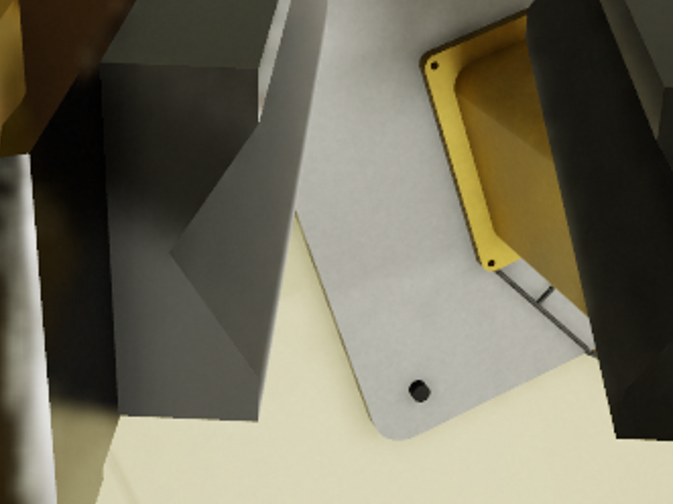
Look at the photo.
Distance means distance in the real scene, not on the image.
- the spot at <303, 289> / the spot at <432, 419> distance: 6.7 in
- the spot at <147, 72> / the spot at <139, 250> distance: 0.4 in
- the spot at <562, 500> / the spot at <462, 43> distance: 18.7 in
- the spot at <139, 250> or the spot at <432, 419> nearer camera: the spot at <139, 250>
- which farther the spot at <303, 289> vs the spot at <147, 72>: the spot at <303, 289>
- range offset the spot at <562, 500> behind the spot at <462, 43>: 10.1 in
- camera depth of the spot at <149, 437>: 43.7 in
